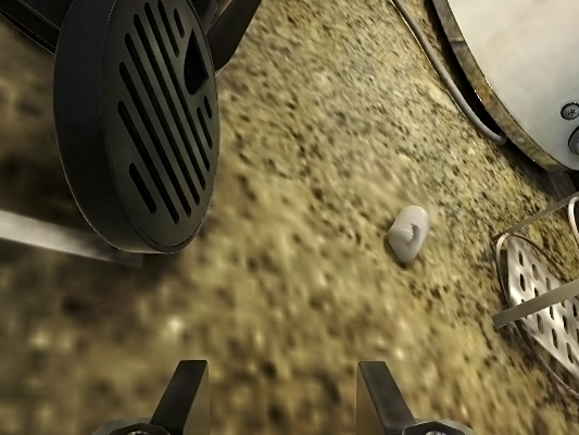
The depth at the grey power cord near (448, 83) is 0.485 metres.
Between the wire rack near (514, 268) and the small rounded cylinder near (403, 227), the nearer to the camera turns out to be the small rounded cylinder.
The distance from the camera to the dark grey slotted disc near (122, 148) is 0.145 metres.
In camera coordinates, point (381, 367) has a depth of 0.131 metres.
When point (502, 258) and point (488, 21) are compared by camera distance, the farther is point (488, 21).
For point (138, 5) versus point (452, 134), the deeper object is point (452, 134).
In terms of distance to the camera, between point (408, 255) and point (449, 234) the larger belongs to point (449, 234).
